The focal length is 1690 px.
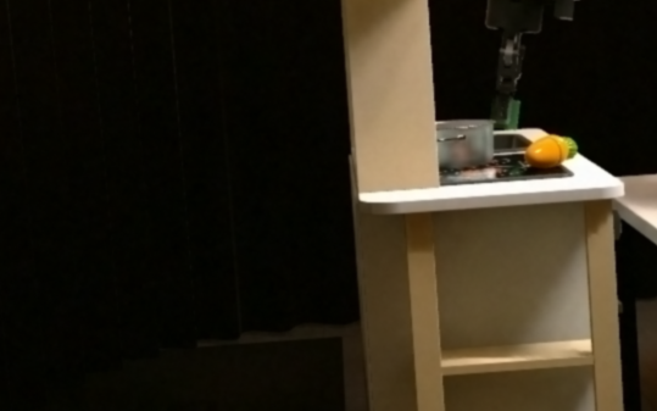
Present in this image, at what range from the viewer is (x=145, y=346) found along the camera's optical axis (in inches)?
147.90

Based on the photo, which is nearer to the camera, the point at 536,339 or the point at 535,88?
the point at 536,339

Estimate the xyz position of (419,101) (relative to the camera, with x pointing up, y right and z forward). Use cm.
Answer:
(11.7, 10.4, 190.7)

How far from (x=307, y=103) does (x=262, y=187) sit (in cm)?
22.5

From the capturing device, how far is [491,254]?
192.8 cm

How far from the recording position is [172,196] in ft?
12.463

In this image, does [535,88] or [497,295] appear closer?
[497,295]

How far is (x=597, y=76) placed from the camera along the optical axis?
402.3 cm

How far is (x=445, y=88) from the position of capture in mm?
4013

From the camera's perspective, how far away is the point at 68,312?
3.509m

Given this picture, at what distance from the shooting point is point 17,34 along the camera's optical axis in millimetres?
3414

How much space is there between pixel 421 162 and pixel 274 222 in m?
2.017

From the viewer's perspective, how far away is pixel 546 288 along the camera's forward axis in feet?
6.340

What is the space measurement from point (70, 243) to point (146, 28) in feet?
1.815

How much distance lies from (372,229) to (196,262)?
2.017 meters

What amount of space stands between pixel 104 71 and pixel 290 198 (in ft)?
1.872

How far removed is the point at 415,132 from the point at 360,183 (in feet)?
0.280

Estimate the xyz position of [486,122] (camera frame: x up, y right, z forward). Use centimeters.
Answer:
(10.5, 20.1, 213.0)

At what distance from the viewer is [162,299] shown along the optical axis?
12.598 ft

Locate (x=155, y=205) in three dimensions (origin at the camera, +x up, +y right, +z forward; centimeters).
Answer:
(0.0, -39.0, 381.3)
